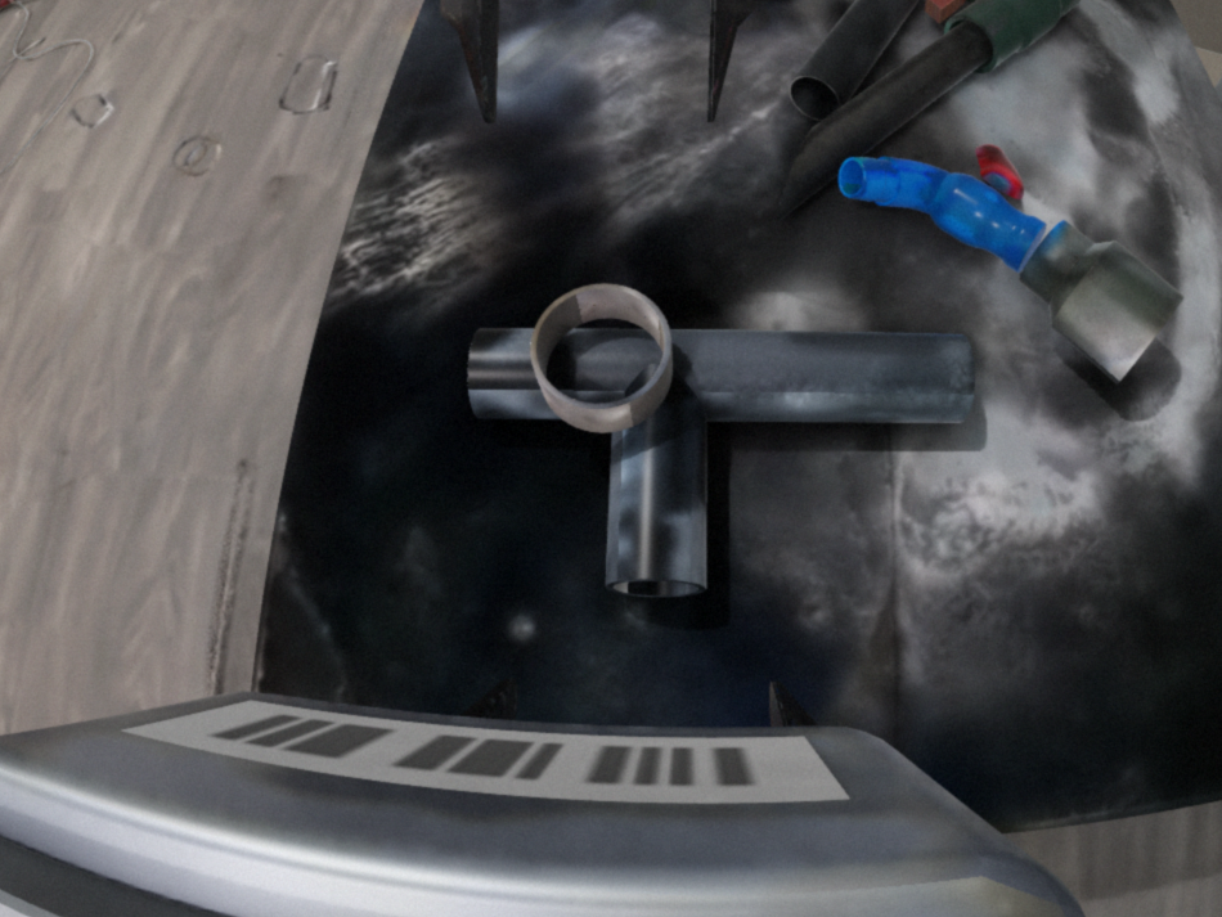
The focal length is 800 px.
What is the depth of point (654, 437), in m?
0.252
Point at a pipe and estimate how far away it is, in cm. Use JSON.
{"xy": [966, 40], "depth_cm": 34.0}
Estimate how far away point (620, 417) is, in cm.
24.3
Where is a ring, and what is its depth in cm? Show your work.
Location: (567, 305)
Opposite edges: (581, 287), (628, 428)
Span in the image = √((628 − 581)² + (428 − 287)²) = 149 px
Physical span ≈ 4.7 cm
Depth = focal length × physical span / span in the image = 800 × 4.7 / 149 = 25.2 cm
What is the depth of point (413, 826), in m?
0.020
